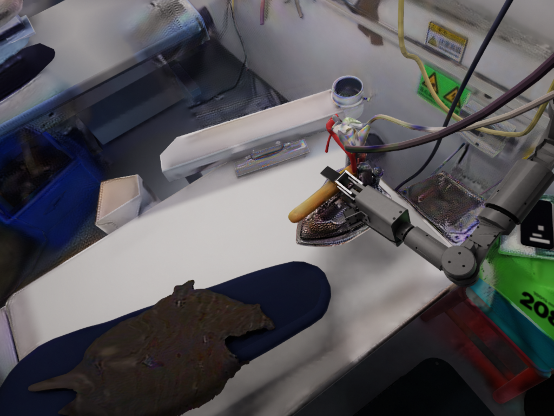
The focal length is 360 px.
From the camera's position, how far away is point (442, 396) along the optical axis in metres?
1.253

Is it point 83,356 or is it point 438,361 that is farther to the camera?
point 438,361

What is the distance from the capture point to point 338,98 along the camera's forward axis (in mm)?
1178

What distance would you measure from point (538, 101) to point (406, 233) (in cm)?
35.3

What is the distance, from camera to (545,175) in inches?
20.98

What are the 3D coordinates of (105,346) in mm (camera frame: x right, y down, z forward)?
(-394, 318, 830)

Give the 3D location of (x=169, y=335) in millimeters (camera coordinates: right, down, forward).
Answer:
(-247, 290, 823)

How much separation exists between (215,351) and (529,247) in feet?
2.927

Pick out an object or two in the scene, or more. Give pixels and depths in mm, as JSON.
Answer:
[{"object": "red stool", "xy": [519, 385], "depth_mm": 1230}, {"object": "dark blue ironing board", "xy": [290, 282], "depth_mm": 860}, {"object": "blue crate", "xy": [66, 177], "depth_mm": 2056}, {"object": "dark brown cloth", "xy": [168, 348], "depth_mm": 806}]

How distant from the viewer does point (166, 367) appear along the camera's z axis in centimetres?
78.5

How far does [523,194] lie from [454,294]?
869mm

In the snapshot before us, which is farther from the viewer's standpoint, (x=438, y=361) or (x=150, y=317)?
(x=438, y=361)

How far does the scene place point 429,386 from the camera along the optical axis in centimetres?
127.3

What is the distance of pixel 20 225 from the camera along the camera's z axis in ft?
6.588

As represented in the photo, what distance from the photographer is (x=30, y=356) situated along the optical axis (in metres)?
0.866

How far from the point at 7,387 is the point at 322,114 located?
1125 millimetres

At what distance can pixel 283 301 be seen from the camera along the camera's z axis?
841 mm

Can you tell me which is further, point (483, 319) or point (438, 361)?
point (438, 361)
